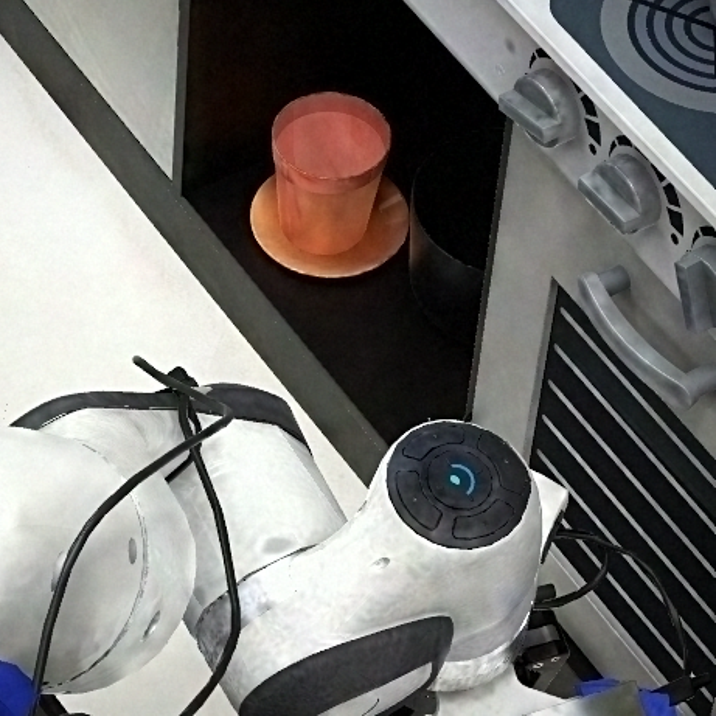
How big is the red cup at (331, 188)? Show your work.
True size ≈ 10.4 cm
Endpoints: (331, 91), (331, 254)
Size in the image = 254 - 91 = 163 px
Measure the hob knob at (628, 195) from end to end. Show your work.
True size ≈ 4.2 cm
Endpoints: (597, 164), (656, 223)
Size in the image = sqrt((656 - 597)^2 + (223 - 164)^2) = 83 px
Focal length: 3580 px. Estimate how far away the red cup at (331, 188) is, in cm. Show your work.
Distance = focal length * true size / size in the image = 3580 * 10.4 / 163 = 228.4 cm
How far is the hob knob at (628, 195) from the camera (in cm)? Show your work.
Distance = focal length * true size / size in the image = 3580 * 4.2 / 83 = 181.2 cm
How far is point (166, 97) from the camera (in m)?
2.271
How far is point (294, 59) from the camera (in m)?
2.280
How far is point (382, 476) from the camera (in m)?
1.700
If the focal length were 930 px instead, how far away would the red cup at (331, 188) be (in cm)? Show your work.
Distance = focal length * true size / size in the image = 930 * 10.4 / 163 = 59.3 cm
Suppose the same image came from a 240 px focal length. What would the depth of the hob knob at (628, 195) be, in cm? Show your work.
Distance = focal length * true size / size in the image = 240 * 4.2 / 83 = 12.1 cm
